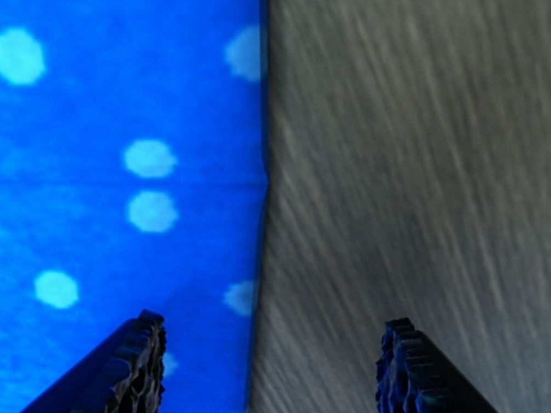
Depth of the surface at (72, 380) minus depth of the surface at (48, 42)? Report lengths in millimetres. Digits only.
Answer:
-21
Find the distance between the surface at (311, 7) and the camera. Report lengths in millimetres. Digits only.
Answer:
98
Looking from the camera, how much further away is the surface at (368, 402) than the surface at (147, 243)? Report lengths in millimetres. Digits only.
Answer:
30
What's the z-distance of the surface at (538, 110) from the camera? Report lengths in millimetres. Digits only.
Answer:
108
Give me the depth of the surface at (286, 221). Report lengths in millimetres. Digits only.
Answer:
118
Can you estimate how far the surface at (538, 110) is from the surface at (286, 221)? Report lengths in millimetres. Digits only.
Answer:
49
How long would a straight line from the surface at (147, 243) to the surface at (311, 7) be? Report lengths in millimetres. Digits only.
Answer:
50
